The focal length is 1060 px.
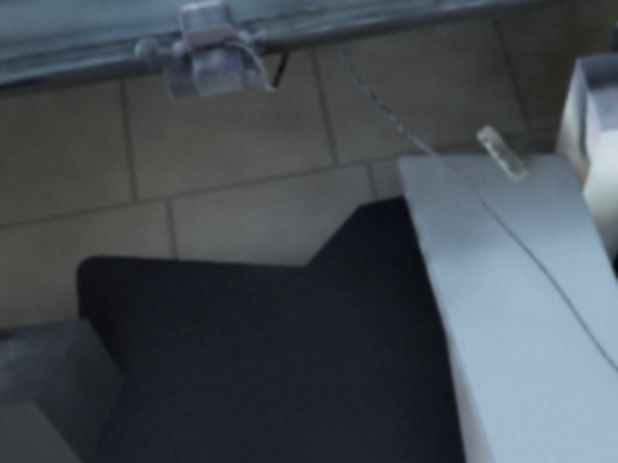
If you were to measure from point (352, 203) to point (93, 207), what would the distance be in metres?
0.436

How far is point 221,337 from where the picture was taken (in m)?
1.689

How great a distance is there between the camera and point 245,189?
1.817 meters

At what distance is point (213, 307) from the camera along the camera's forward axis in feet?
5.618

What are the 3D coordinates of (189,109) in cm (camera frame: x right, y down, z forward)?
(-20.9, -21.7, 189.6)

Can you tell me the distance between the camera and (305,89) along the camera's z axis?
6.227 feet

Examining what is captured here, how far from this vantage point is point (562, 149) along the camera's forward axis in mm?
1340

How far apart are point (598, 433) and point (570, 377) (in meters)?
0.066

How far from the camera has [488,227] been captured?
1198 millimetres

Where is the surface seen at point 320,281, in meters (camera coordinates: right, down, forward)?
(0.019, 0.081, 1.712)

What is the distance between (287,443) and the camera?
1.602 meters

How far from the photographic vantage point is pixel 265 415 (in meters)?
1.625

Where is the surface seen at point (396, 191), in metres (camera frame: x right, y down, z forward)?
(0.150, -0.069, 1.795)

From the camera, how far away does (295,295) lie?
1.705m

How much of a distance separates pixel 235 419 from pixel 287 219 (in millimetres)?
354
